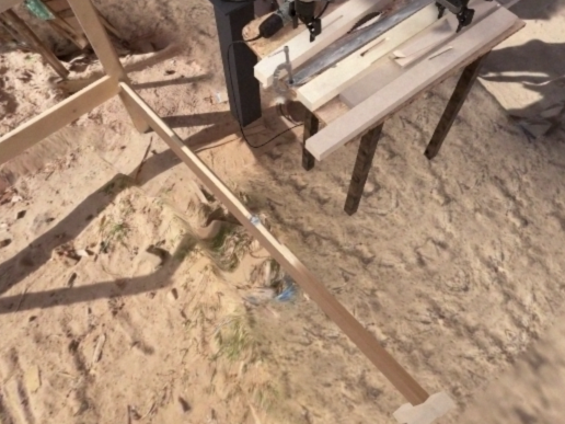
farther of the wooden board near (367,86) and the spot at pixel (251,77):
The spot at pixel (251,77).
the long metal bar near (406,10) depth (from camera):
6 feet.
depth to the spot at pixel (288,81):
6 feet.
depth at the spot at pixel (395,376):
5 feet.
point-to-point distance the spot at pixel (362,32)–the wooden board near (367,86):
1 foot.
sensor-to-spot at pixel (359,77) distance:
6 feet.
